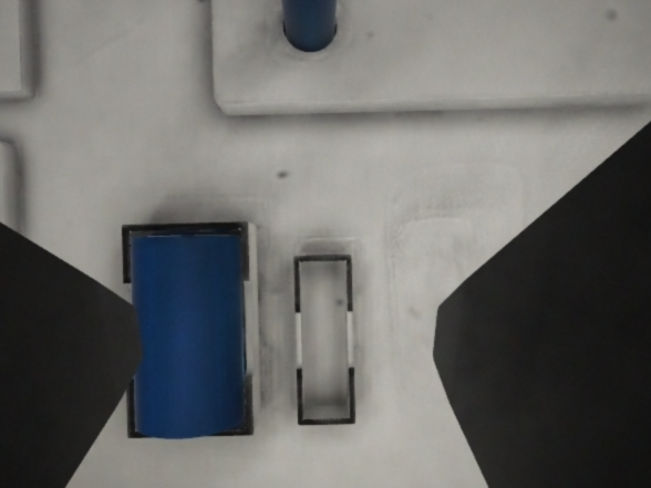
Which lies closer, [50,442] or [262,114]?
[50,442]

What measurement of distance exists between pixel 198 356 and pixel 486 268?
97 millimetres

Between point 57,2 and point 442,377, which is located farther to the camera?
point 57,2

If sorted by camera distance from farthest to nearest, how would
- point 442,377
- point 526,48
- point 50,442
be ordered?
point 526,48 > point 442,377 > point 50,442

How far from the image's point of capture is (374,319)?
0.573 ft

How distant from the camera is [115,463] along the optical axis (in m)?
0.173

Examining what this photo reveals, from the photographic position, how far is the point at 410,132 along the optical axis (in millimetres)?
175

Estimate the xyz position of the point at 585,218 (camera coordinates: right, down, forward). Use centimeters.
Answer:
(2.4, -0.2, 4.7)

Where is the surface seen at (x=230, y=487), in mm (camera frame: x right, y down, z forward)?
(-33, 85, 173)

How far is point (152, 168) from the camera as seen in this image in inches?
6.83

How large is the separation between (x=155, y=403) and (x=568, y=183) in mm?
153

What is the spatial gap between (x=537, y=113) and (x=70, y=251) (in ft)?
0.556

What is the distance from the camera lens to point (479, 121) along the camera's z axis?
0.176m

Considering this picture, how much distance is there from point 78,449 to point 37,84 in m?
0.147

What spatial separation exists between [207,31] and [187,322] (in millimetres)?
102

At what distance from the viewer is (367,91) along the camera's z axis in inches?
6.35

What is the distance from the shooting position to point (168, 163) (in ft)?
0.570

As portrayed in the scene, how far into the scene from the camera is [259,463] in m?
0.174

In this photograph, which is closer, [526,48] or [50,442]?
[50,442]

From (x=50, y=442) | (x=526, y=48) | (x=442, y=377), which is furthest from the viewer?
(x=526, y=48)

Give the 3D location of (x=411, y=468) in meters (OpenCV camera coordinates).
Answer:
(0.030, 0.079, 0.175)

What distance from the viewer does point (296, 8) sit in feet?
0.442

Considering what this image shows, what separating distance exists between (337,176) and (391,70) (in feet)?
0.127
